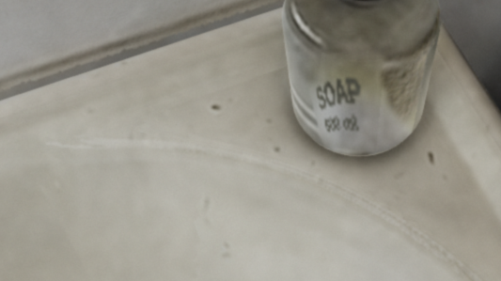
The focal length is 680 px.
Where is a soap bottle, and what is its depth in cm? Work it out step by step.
Location: (359, 70)
Edge pixels: (284, 46), (433, 62)
Span in pixels = sqrt((433 - 284)**2 + (62 - 46)**2) = 150 px
Actual span ~ 7.1 cm
Distance = focal length * actual span / span in pixels = 680 * 7.1 / 150 = 32.2 cm
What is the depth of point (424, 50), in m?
0.31
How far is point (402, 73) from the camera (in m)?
0.31
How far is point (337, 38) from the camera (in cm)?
29.9
